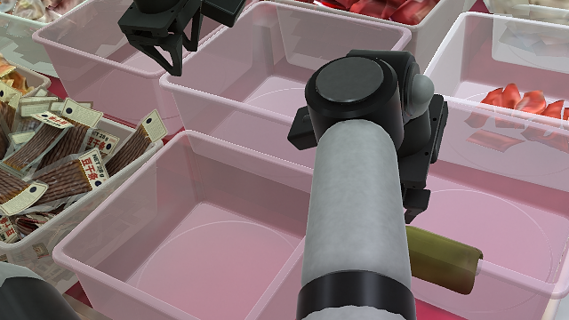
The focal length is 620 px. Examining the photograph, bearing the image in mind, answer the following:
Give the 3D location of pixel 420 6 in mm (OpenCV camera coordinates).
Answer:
(231, -260, 1043)

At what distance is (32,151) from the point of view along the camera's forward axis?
0.935m

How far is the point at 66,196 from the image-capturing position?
0.899 m

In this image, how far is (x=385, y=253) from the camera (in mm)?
325

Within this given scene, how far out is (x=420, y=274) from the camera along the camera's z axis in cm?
76.9

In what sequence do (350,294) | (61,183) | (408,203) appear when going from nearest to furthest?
(350,294) < (408,203) < (61,183)

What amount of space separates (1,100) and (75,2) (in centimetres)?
32.2

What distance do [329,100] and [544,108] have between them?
88.0 cm

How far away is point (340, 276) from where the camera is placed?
0.313 metres

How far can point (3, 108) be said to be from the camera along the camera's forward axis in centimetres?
100.4

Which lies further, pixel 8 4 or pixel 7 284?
pixel 8 4

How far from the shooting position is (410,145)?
21.59 inches

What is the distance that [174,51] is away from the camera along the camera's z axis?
733 millimetres

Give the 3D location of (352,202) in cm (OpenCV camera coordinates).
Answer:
(3.8, 2.4, 34.7)

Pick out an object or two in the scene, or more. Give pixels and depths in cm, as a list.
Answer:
- brown snack packet [32, 153]: 93.1 cm
- olive green block [457, 268]: 72.9 cm

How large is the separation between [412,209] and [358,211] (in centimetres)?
24.1

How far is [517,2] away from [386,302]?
104.2 centimetres

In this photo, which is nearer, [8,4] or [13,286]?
[13,286]
